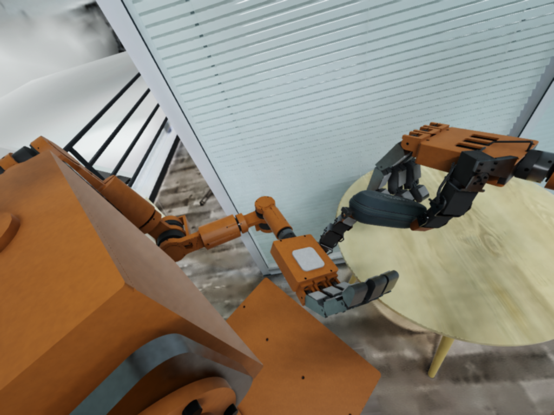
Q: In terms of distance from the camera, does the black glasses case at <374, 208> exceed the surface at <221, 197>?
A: No
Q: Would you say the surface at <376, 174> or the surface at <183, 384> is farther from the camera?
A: The surface at <376, 174>
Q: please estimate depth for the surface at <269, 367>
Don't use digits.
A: Eight hundred eighty millimetres
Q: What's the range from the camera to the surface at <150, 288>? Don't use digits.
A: One hundred sixty-five millimetres
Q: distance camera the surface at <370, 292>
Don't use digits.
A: Three hundred seventy-nine millimetres
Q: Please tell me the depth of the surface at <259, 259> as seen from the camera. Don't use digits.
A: One thousand three hundred twenty-five millimetres
